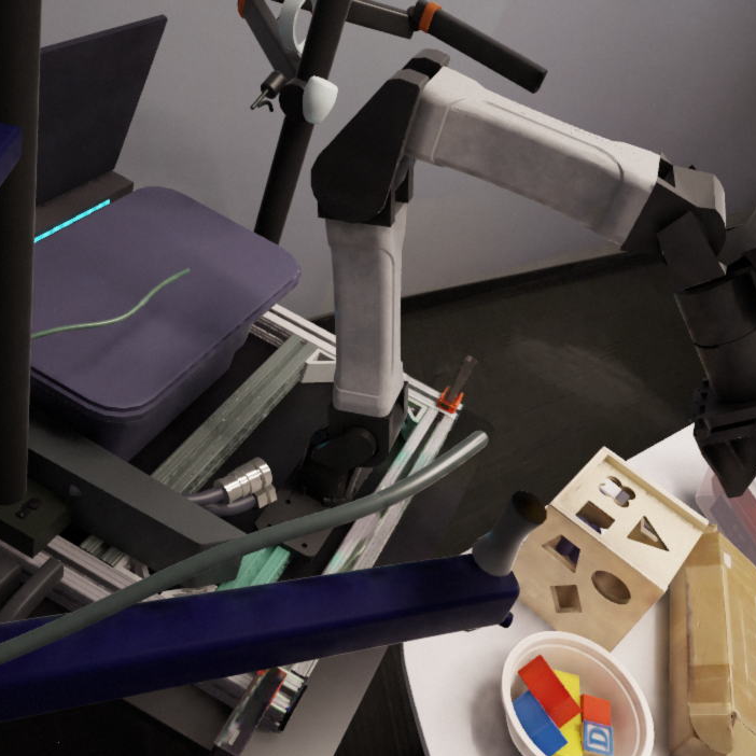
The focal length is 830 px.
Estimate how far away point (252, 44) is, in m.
1.574
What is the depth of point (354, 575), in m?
0.295
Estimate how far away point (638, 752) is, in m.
0.775
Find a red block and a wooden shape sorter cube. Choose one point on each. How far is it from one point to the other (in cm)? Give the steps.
Red block: at (544, 680), depth ≈ 79.9 cm
Wooden shape sorter cube: at (592, 603), depth ≈ 87.0 cm
Gap in the image plane ≈ 8.6 cm
Depth gap = 87.0 - 79.9 = 7.1 cm
Straight-line distance = sqrt(gap in the image plane^2 + depth gap^2) = sqrt(8.6^2 + 7.1^2) = 11.2 cm
